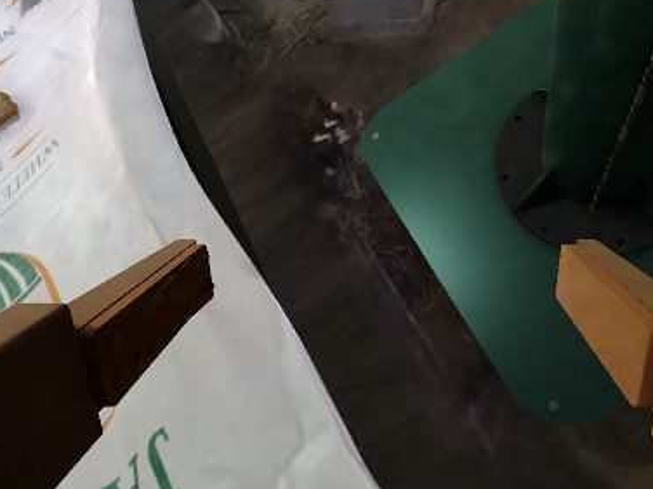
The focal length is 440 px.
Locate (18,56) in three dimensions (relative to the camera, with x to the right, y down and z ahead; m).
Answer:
(-0.258, -0.163, 0.434)

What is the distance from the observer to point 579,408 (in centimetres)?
45.6

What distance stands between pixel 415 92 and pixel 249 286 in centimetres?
49.4

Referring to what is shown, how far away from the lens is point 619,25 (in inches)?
9.08

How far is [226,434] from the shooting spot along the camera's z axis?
25.4 centimetres

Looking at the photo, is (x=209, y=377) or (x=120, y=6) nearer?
(x=209, y=377)

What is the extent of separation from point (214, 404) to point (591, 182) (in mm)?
413

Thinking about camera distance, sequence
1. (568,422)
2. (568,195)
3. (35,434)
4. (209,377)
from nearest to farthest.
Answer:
1. (35,434)
2. (209,377)
3. (568,422)
4. (568,195)

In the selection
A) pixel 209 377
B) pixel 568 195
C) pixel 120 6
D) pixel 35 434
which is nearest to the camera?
pixel 35 434

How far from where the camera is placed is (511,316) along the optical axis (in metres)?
0.510

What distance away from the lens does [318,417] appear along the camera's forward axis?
0.227 metres

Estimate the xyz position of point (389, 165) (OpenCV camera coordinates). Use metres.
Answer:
(0.095, -0.114, 0.628)

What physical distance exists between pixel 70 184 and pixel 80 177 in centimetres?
1.1

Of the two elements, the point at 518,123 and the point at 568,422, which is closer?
the point at 568,422

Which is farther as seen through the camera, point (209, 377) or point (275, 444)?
point (209, 377)

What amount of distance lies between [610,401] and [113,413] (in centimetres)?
46.8

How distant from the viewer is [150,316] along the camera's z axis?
3.00 inches

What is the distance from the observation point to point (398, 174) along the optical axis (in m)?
0.619

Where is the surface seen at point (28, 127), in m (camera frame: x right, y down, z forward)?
(-0.226, -0.092, 0.393)

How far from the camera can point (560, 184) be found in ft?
1.592

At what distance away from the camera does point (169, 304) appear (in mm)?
83

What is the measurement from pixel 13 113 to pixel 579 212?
0.567 m
